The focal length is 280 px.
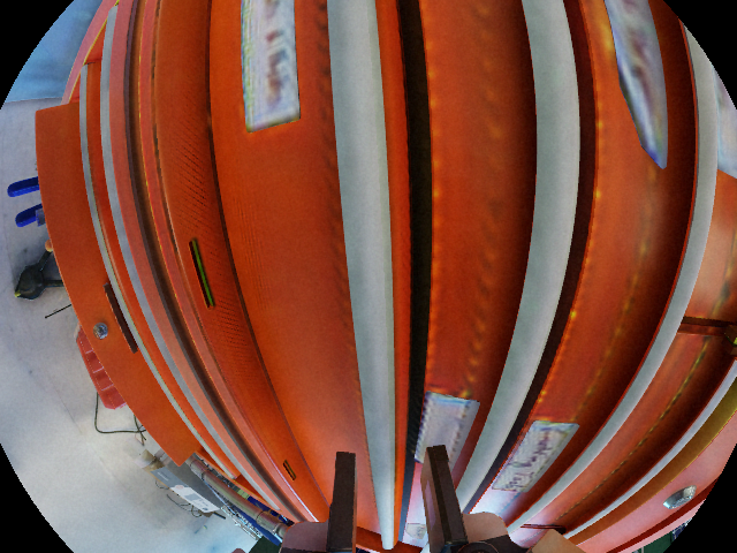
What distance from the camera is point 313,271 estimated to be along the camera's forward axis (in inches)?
4.09

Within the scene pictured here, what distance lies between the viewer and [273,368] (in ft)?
0.48

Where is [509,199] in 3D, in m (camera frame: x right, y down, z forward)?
(0.037, -0.020, 0.065)

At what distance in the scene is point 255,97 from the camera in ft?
0.27

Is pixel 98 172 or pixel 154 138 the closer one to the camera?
pixel 154 138

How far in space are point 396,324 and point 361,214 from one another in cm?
3.6

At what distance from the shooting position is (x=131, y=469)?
0.48 m

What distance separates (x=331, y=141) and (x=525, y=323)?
0.251ft

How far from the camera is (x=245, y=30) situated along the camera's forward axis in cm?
7.1

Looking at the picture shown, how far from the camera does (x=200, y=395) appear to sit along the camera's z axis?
0.512 feet

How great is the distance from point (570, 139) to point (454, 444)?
0.417 feet

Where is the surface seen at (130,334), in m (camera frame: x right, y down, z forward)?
(-0.305, 0.074, 0.260)

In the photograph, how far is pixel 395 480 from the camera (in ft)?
0.43

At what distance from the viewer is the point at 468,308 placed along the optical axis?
3.25 inches

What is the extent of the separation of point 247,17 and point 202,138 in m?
0.06

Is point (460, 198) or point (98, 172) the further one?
point (98, 172)

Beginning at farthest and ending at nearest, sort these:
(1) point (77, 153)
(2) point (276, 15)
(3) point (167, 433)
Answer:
1. (3) point (167, 433)
2. (1) point (77, 153)
3. (2) point (276, 15)
